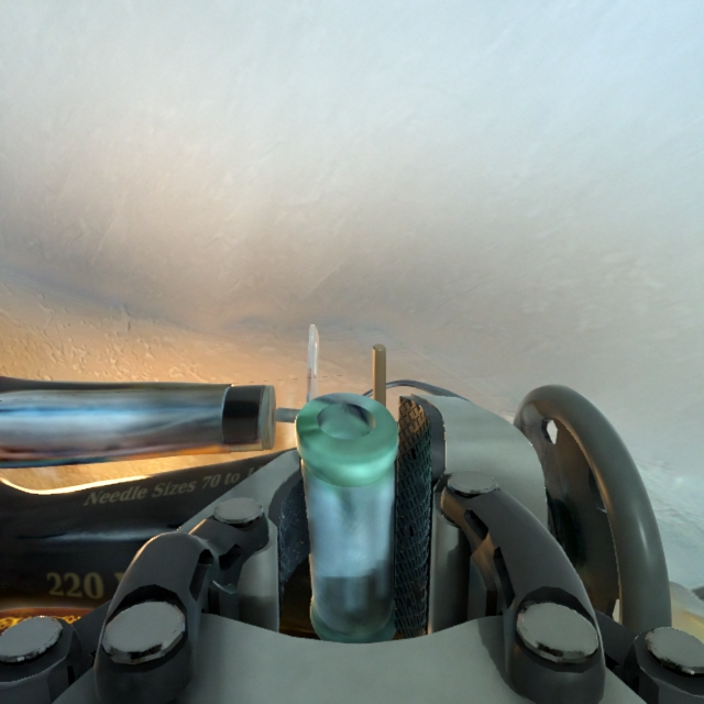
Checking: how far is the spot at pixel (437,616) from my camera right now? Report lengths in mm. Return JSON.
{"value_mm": 91}
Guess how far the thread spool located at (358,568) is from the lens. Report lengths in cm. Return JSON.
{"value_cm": 12.0}
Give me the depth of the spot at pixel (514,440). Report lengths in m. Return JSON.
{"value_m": 0.098}
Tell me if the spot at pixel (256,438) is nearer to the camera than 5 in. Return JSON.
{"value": false}
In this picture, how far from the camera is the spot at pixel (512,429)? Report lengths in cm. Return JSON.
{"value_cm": 10.0}
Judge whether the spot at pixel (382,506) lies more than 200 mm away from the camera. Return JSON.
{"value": false}
